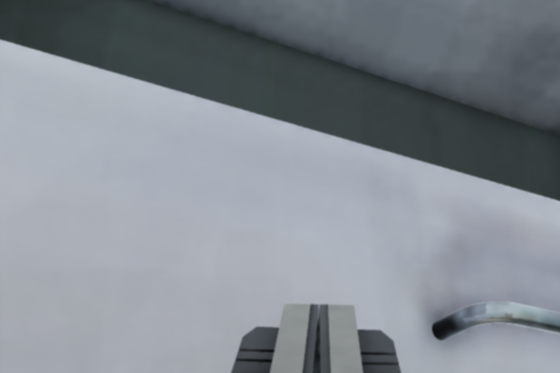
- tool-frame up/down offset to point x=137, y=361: 3 cm down
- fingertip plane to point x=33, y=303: 7 cm
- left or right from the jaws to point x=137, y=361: left
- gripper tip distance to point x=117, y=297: 11 cm
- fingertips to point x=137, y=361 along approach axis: 8 cm
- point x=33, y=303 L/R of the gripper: left
